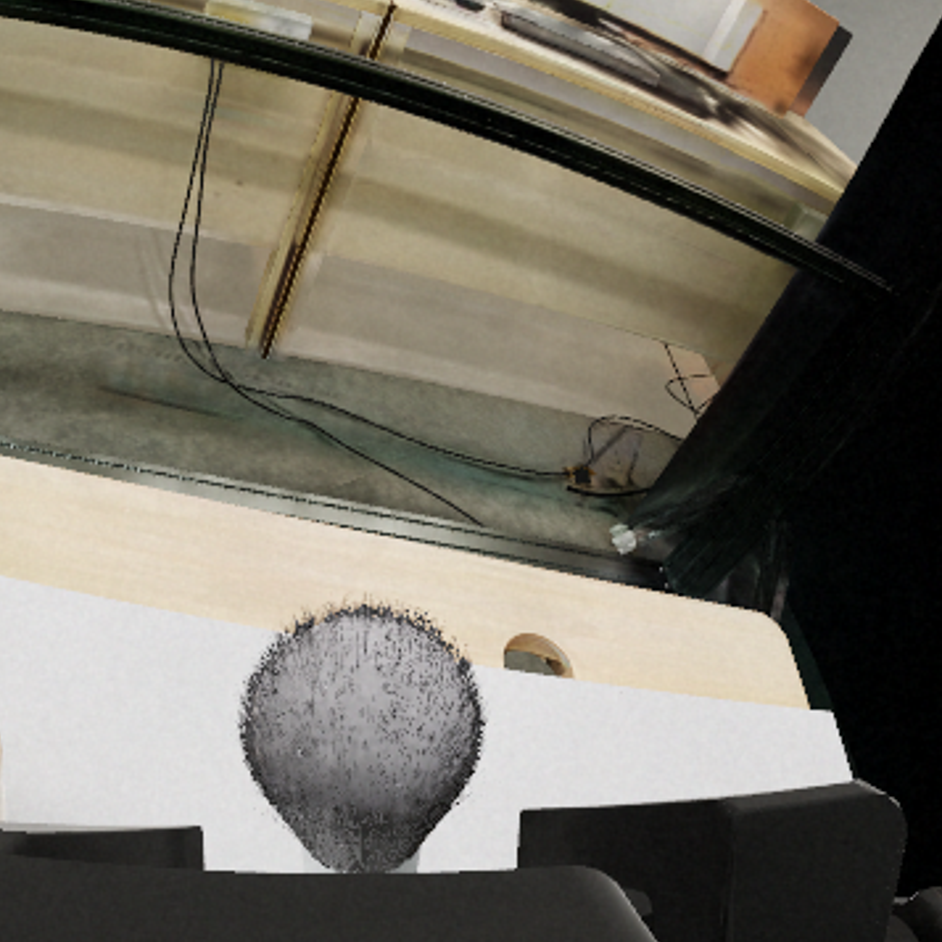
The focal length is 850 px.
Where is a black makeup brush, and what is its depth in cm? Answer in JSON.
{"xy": [357, 771], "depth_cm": 10.2}
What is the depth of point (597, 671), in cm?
53.7
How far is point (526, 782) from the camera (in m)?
0.441
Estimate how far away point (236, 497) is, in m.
1.407
